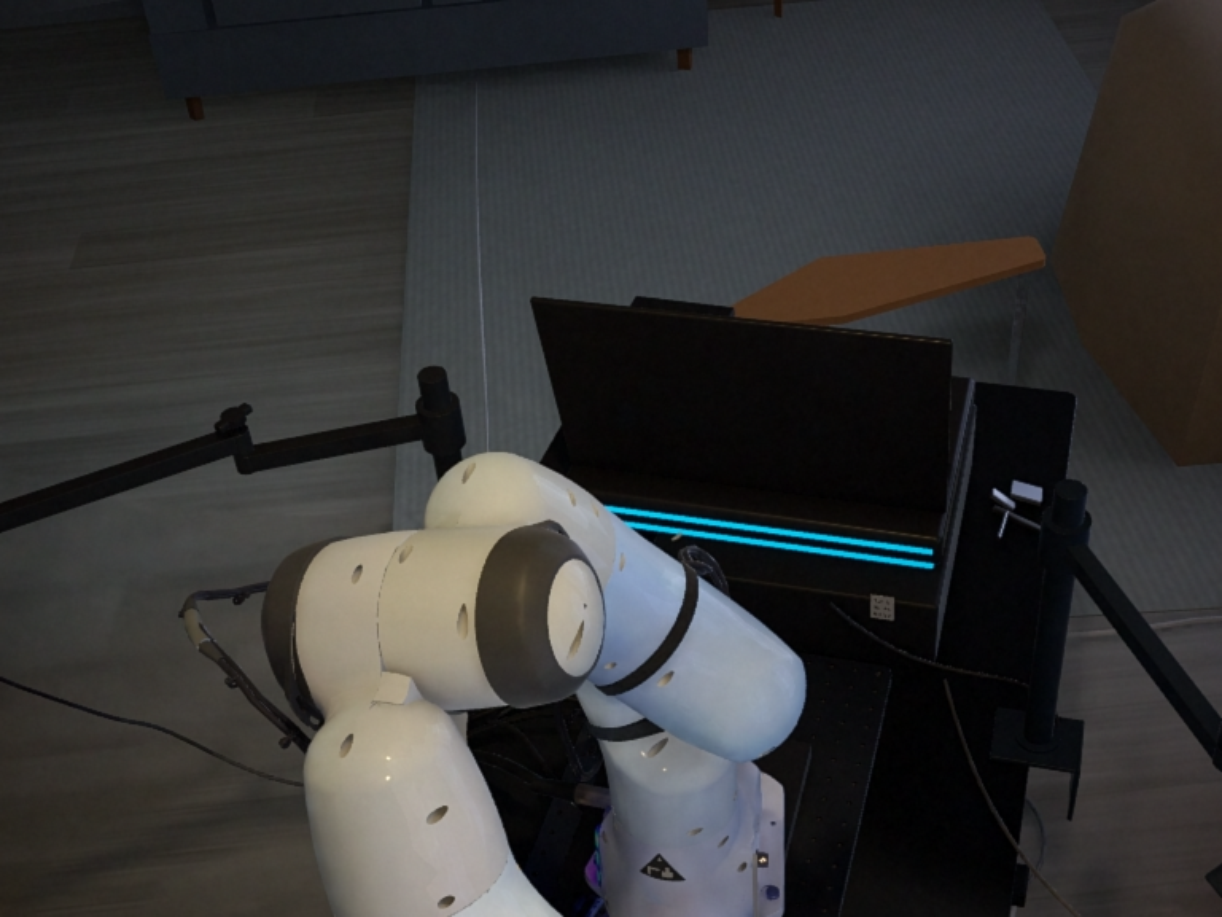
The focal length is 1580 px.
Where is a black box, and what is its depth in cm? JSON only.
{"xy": [829, 476], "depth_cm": 169.1}
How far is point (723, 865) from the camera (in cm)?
136.4
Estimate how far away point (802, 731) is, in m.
1.640
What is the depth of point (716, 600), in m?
1.170
